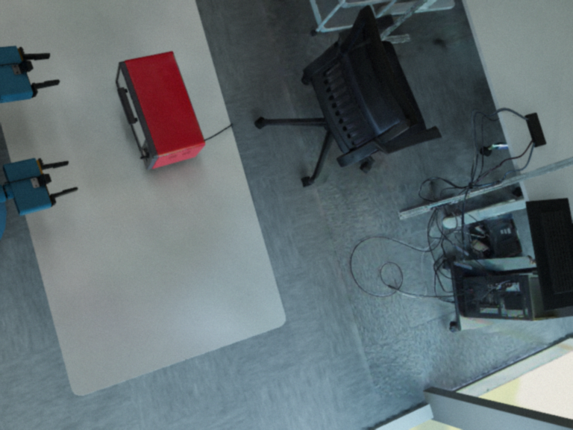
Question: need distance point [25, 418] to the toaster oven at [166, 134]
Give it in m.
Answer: 1.44 m

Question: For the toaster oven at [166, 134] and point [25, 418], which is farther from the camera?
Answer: point [25, 418]

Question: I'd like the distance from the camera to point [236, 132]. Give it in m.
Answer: 2.85 m

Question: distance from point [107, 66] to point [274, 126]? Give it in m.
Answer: 1.15 m

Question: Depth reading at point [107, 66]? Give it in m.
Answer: 1.94 m

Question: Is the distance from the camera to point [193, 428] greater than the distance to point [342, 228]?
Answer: nope

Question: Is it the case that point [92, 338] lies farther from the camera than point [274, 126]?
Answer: nope

